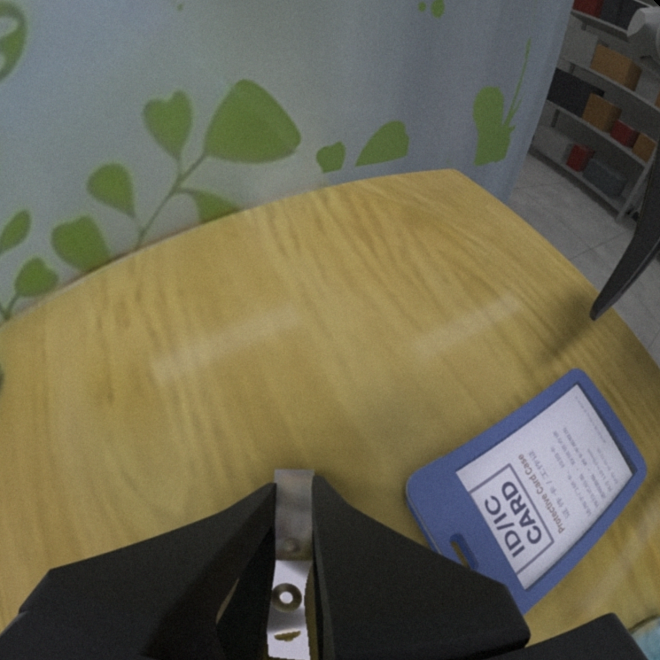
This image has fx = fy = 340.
<question>distance camera the blue card case near <553, 455>
(in inches) Roughly is fine.</question>
<answer>4 inches</answer>
<question>What's the camera depth reading for pixel <488, 537>? (in inches) Roughly is fine.</question>
<answer>4 inches</answer>
<question>Quick one: depth of pixel <55, 531>? (in inches) Roughly is fine.</question>
<answer>3 inches</answer>
<question>Length of the straight line joining pixel <55, 531> and the blue card case near <553, 455>? (in inches) Roughly is fine.</question>
<answer>8 inches</answer>
<question>How far away does pixel <440, 450> sit from the point where this was shot? (in inches) Roughly is fine.</question>
<answer>5 inches</answer>
